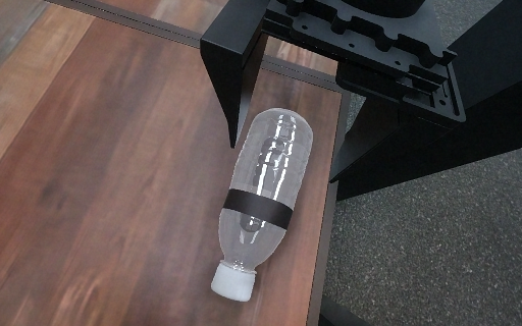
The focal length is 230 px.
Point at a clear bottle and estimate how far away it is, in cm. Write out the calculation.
Position in the image: (268, 220)
Edge pixels: (238, 270), (288, 110)
Size in the image = √((288 − 238)² + (270 − 110)²) = 168 px
True size ≈ 13.8 cm
Depth = focal length × true size / size in the image = 230 × 13.8 / 168 = 18.9 cm
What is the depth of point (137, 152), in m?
0.237
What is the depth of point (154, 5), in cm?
29.1
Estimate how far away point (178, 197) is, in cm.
23.0
